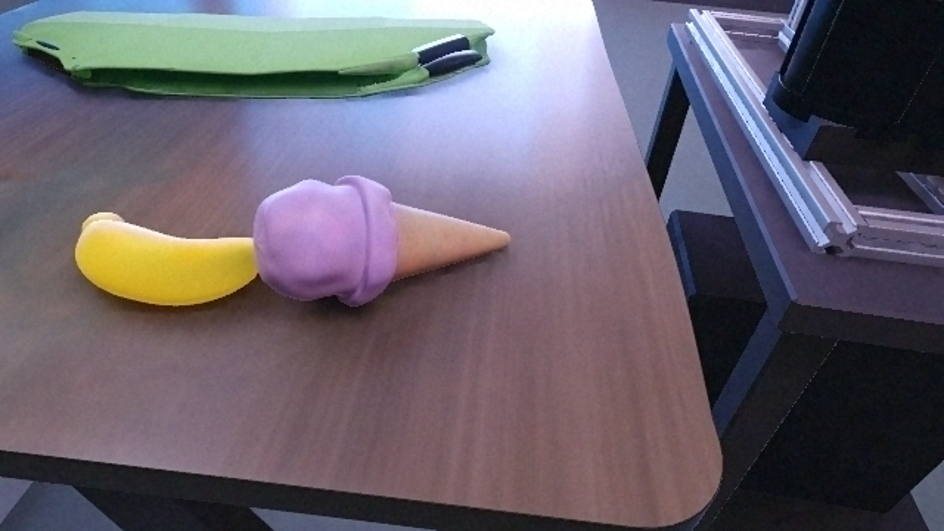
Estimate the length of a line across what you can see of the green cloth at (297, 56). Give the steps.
Physical size: about 26.6 cm
Opposite edges: (22, 52), (491, 60)
Size in the image = sqrt((491 - 22)^2 + (60 - 52)^2) = 469 px
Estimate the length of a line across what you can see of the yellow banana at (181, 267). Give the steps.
Physical size: about 5.4 cm
Opposite edges: (75, 248), (252, 280)
Size in the image = sqrt((252 - 75)^2 + (280 - 248)^2) = 180 px
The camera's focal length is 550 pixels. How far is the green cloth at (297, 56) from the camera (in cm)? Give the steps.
Depth = focal length * physical size / size in the image = 550 * 26.6 / 469 = 31.2 cm
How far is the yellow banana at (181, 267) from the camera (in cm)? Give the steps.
Depth = focal length * physical size / size in the image = 550 * 5.4 / 180 = 16.5 cm
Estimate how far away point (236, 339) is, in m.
0.168
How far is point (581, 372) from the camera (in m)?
0.166
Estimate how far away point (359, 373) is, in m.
0.161
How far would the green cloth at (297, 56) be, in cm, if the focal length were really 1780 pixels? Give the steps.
Depth = focal length * physical size / size in the image = 1780 * 26.6 / 469 = 101.0 cm
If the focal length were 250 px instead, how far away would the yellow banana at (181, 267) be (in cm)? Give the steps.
Depth = focal length * physical size / size in the image = 250 * 5.4 / 180 = 7.5 cm
